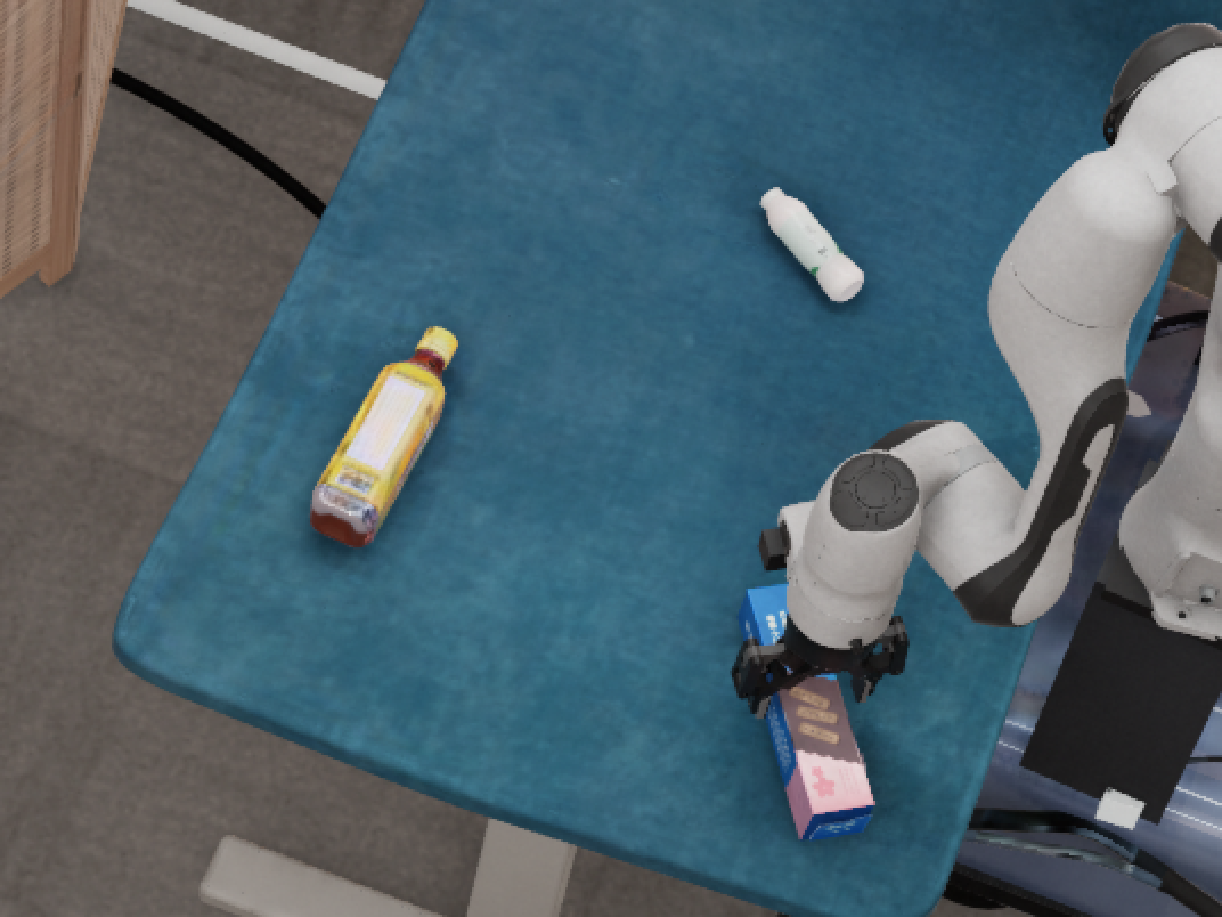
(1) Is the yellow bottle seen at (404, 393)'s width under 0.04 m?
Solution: No
